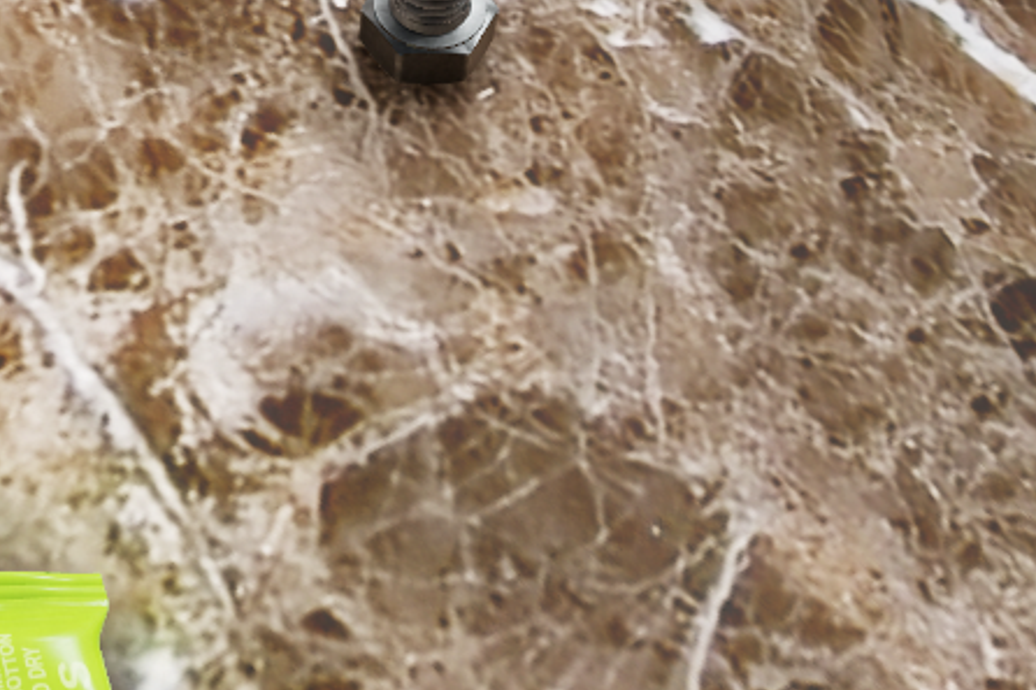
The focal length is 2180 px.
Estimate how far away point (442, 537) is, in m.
0.339
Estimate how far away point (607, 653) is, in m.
0.329
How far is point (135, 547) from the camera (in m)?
0.336
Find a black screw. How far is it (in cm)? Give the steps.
Position in the image: (442, 38)
Edges: (360, 18), (497, 18)
Size in the image = 497 - 360 = 137 px
True size ≈ 2.4 cm
Distance from the camera = focal length · true size / size in the image = 2180 · 2.4 / 137 = 38.2 cm
